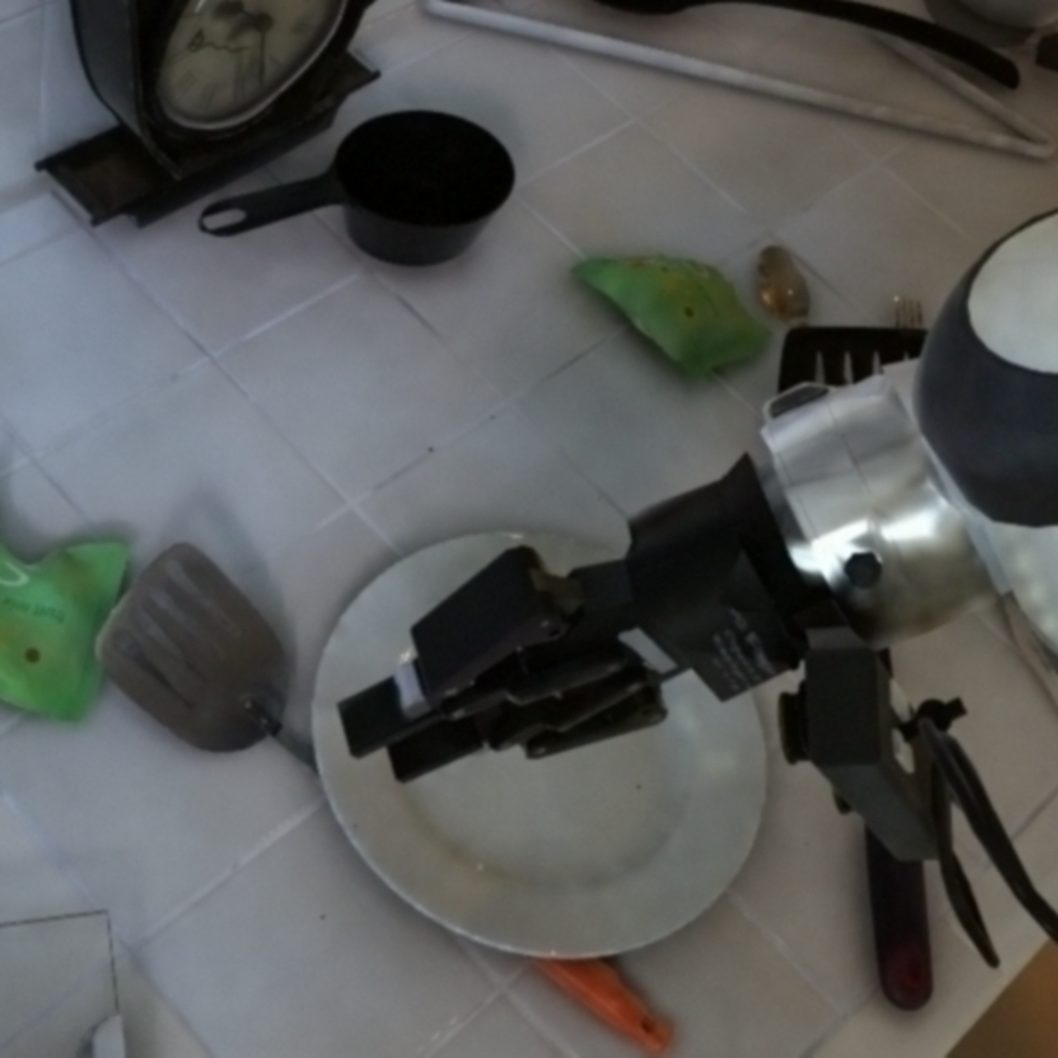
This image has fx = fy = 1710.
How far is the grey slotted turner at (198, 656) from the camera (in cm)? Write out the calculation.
Real span ≈ 11.5 cm
Edge pixels: (129, 588), (312, 770)
Span in the image = √((312 - 129)² + (770 - 588)²) = 258 px
Distance from the camera = focal length · real span / span in the image = 1710 · 11.5 / 258 = 76.2 cm
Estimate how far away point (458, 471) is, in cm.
87.6
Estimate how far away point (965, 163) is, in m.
1.093
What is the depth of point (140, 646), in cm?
75.5
